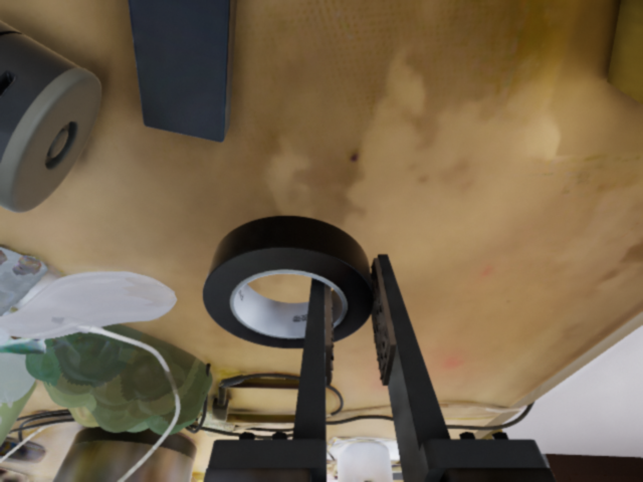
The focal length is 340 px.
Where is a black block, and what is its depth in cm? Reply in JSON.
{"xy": [168, 51], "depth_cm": 11.4}
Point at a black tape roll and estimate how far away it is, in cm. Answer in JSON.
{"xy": [252, 315], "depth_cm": 15.4}
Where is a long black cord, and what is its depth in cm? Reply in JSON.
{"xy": [527, 410], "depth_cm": 36.3}
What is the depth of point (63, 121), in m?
0.114
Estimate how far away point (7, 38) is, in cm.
10.2
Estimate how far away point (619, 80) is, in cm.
12.6
